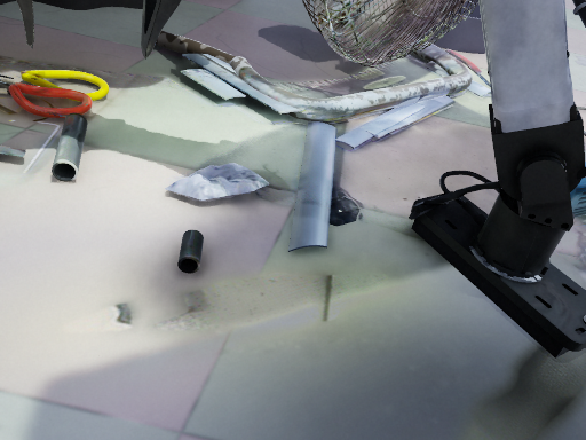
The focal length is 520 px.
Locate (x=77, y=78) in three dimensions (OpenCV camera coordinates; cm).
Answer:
(-27.3, -17.9, 66.1)

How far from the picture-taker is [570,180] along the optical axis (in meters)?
0.401

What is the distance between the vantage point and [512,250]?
1.464 ft

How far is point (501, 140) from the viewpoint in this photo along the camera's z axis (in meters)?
0.398

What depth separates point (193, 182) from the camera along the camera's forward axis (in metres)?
0.508

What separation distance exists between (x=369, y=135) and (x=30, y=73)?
42.8 centimetres

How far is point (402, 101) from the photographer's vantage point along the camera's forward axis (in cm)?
77.6

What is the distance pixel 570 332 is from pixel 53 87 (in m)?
0.603

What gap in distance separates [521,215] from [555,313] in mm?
89

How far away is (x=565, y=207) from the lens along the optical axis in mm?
402

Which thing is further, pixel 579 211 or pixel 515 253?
pixel 579 211

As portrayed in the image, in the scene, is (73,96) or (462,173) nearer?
(462,173)

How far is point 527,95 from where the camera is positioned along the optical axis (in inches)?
14.88

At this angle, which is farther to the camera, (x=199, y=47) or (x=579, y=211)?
(x=199, y=47)

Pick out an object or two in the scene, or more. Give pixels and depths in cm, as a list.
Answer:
- scissors (87, 100): 61.1 cm
- curved blue-grey strip (317, 197): 54.1 cm
- rusty caged floor fan (370, 32): 73.4 cm
- flat pale strip (223, 91): 69.0 cm
- crumpled paper (218, 178): 51.6 cm

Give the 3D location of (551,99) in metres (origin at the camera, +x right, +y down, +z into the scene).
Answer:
(0.185, -0.087, 0.374)

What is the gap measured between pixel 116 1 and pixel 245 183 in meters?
0.604

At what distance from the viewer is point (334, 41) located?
68.4 centimetres
